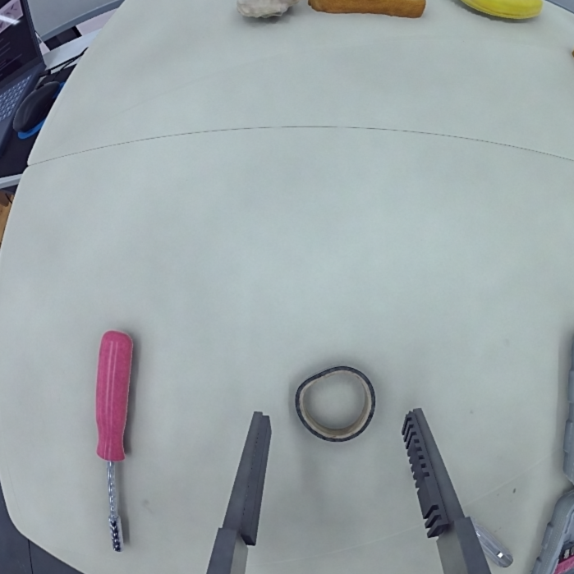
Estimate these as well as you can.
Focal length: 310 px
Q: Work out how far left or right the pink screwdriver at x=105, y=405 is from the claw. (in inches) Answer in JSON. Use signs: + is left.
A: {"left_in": 5.4}
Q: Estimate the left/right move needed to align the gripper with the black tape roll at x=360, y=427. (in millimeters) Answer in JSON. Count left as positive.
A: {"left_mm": -14}
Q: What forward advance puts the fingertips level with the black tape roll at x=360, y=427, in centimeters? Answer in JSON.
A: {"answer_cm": 2.1}
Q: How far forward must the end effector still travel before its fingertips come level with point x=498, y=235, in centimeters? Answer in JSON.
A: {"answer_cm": 9.3}
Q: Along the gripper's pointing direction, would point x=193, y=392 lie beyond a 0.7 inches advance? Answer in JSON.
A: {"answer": true}
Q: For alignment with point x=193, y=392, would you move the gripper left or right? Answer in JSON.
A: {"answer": "left"}
